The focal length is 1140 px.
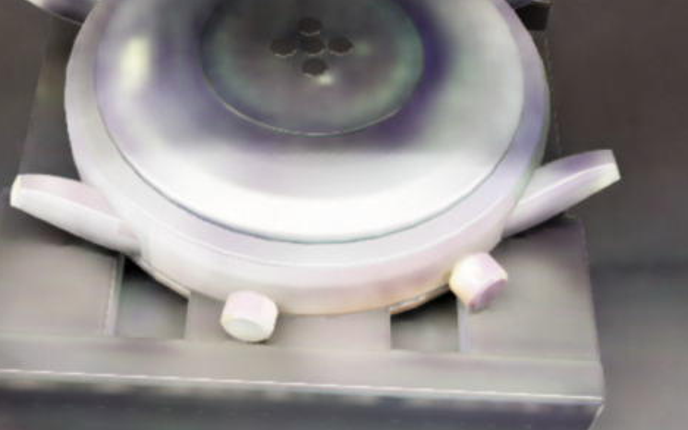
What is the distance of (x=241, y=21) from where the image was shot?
0.117m

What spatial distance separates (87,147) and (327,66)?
0.025 meters

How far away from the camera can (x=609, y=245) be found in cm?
13.6

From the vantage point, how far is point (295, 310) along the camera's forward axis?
0.355ft

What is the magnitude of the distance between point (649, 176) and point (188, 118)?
0.063 m

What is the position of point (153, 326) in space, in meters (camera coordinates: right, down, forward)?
(-0.019, 0.011, 0.113)

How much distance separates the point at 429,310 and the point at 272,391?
0.067 feet

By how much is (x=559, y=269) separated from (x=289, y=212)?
0.096 ft

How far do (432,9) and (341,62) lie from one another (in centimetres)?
1.3

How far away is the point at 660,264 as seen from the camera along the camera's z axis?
13.5 cm

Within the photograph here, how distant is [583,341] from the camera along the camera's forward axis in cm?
11.0

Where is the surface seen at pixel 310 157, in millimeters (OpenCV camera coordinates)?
(-3, -5, 107)

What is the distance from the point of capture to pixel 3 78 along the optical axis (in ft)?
0.474

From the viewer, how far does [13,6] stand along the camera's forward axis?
152mm

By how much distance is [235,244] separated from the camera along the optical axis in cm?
10.5

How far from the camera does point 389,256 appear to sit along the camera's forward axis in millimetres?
105

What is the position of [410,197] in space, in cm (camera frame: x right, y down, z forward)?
(0.6, -0.2, 10.7)

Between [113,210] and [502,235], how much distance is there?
0.127ft
